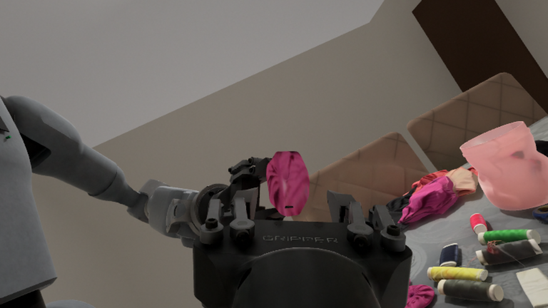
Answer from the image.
The magenta rosette at 287,190 — how long is it in cm? Leave out the unit.
5.9
What's the grasp width for the magenta rosette at 287,190 in cm? Leave out the unit.
3.8
I'd like the distance from the camera to the red thread spool at 481,226. In cm, please. Leave out the unit.
41.6
